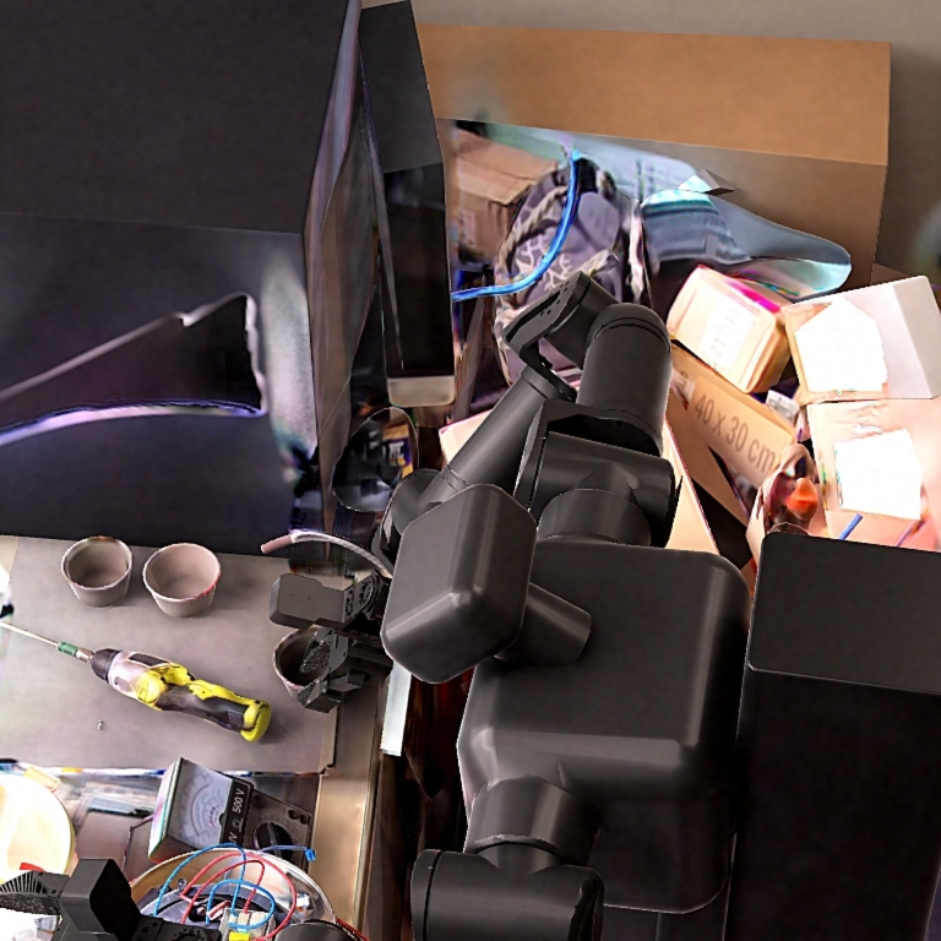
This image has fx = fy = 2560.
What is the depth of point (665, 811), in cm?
201.8
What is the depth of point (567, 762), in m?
2.017
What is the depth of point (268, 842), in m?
2.672
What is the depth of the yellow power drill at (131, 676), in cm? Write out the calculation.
Physical size ≈ 5.1 cm
Edges: (125, 695), (141, 653)
Size in the image = √((141 - 125)² + (695 - 653)²) = 45 px
Distance = focal length · physical size / size in the image = 2560 · 5.1 / 45 = 290.1 cm
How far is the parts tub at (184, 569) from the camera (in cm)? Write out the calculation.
Physical size ≈ 8.8 cm
Edges: (168, 614), (190, 544)
Size in the image = √((190 - 168)² + (614 - 544)²) = 73 px
Distance = focal length · physical size / size in the image = 2560 · 8.8 / 73 = 308.6 cm
